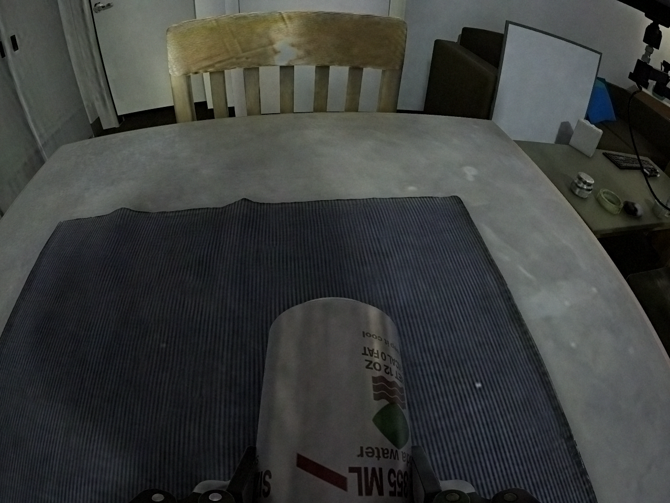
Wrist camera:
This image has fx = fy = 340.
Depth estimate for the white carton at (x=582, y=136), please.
117.3 cm
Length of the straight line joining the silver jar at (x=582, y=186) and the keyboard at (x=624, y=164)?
65.1 cm
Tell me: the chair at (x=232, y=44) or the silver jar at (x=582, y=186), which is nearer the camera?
the chair
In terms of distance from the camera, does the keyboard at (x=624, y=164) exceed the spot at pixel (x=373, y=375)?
yes
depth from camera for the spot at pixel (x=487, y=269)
27.0 cm
